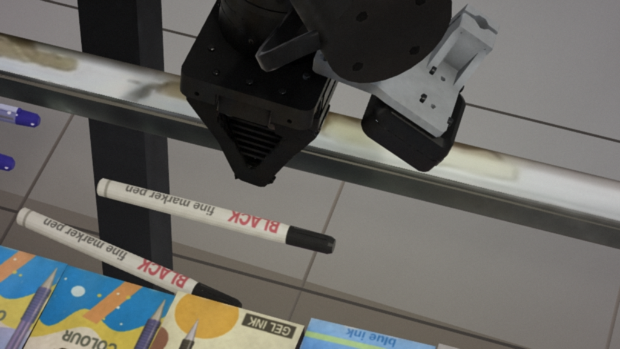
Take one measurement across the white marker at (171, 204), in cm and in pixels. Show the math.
Physical size ≈ 10.7 cm
Edge pixels: (97, 185), (286, 234)
Size in pixels = √((286 - 97)² + (234 - 185)²) = 195 px
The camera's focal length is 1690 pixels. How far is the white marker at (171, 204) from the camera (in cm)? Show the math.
Distance = focal length · physical size / size in pixels = 1690 · 10.7 / 195 = 92.7 cm
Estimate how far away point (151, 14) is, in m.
1.132
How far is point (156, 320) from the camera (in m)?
0.840
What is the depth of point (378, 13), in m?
0.677
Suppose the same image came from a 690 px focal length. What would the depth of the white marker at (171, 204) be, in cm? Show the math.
Distance = focal length · physical size / size in pixels = 690 · 10.7 / 195 = 37.9 cm
